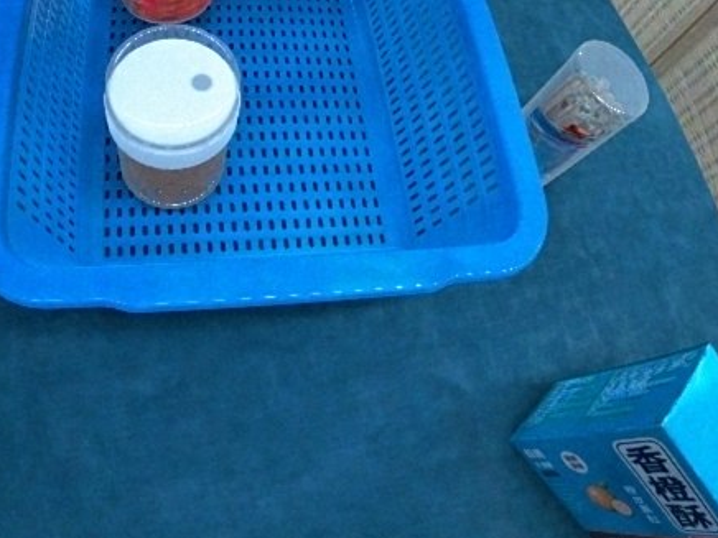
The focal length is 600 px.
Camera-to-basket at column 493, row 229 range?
11.7in.

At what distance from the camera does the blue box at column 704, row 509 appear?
9.6in.

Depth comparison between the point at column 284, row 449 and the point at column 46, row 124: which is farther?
The point at column 284, row 449.

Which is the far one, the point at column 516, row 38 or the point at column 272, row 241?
The point at column 516, row 38.

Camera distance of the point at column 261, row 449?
12.5in.

